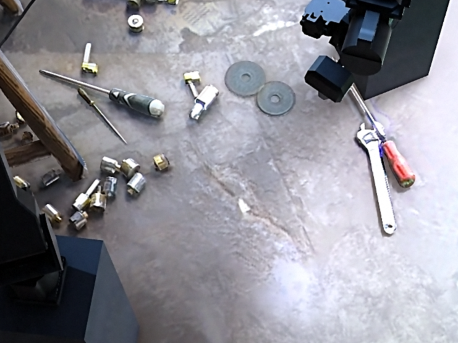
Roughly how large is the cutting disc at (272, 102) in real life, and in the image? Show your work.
True span ≈ 7.9 cm
Endpoints: (262, 114), (288, 85)
Apparent span = √((288 − 262)² + (114 − 85)²) = 39 px
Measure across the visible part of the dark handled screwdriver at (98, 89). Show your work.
True span ≈ 26.0 cm
Endpoints: (39, 69), (163, 111)
Apparent span = √((163 − 39)² + (111 − 69)²) = 131 px
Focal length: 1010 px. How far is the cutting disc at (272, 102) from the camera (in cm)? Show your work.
Distance = focal length × true span / apparent span = 1010 × 7.9 / 39 = 204.6 cm
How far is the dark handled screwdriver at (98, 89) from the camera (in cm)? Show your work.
Distance = focal length × true span / apparent span = 1010 × 26.0 / 131 = 200.5 cm
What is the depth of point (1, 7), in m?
1.907
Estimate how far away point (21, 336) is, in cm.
132.8
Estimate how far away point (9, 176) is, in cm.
116.8
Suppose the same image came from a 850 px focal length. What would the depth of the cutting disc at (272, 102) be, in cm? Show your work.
Distance = focal length × true span / apparent span = 850 × 7.9 / 39 = 172.2 cm
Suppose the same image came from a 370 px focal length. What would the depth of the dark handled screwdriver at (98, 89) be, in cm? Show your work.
Distance = focal length × true span / apparent span = 370 × 26.0 / 131 = 73.4 cm
